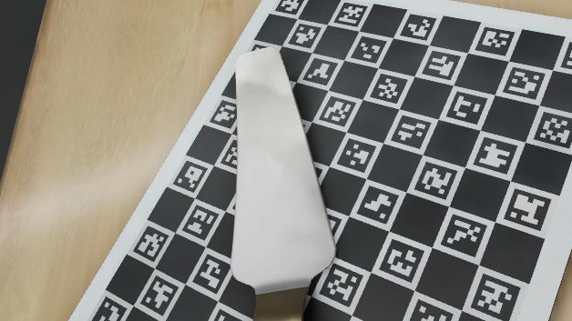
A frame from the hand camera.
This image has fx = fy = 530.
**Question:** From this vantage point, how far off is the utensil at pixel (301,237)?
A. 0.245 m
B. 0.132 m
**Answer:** A

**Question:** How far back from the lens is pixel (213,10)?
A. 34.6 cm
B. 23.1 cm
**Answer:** A

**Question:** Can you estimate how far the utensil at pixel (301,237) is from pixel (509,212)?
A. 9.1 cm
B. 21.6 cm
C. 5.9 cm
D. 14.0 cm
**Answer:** A

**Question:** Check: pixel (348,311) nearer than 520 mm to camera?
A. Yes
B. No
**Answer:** A

